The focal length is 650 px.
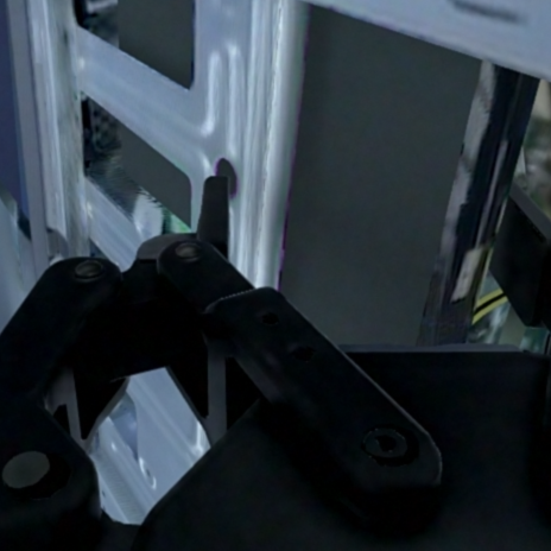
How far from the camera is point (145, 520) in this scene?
0.264 feet

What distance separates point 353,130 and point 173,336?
6.3 cm

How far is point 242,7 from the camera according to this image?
149 mm

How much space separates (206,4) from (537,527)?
0.14 metres

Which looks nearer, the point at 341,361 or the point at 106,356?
the point at 341,361

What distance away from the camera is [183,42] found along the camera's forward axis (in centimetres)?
19.1

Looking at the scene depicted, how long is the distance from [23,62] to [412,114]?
18.0 centimetres

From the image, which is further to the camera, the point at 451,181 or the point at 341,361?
the point at 451,181

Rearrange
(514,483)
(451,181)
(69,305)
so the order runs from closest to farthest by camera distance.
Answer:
(514,483), (69,305), (451,181)

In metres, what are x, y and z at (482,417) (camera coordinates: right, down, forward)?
(0.028, 0.018, 0.092)

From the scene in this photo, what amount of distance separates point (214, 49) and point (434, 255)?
78 mm

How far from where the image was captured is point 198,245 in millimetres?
124

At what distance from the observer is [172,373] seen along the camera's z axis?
12.9 centimetres

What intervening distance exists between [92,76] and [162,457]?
6.41 inches

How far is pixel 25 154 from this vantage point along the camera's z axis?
0.28m

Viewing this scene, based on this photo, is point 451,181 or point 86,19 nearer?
point 451,181

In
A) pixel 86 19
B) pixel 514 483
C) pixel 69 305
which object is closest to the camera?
pixel 514 483

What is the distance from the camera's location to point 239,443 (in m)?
0.09

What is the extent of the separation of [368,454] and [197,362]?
5.8cm

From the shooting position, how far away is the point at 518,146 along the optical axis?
0.14 m

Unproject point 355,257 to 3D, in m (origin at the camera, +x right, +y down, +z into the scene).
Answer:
(0.020, -0.005, 0.163)

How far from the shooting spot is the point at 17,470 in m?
0.08

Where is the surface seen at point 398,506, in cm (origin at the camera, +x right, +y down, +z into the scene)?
(1.3, 2.4, 7.6)
